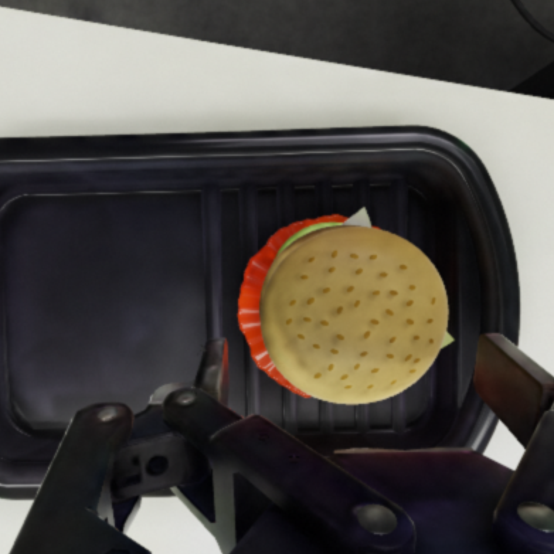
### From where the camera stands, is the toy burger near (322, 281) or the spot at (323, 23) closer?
toy burger near (322, 281)

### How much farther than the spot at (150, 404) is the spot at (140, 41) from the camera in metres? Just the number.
0.093

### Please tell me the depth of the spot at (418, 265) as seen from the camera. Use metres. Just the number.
0.161

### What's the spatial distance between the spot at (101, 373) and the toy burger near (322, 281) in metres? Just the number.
0.125

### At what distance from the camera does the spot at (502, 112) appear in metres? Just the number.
0.221

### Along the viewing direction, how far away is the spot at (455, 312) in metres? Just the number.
0.203

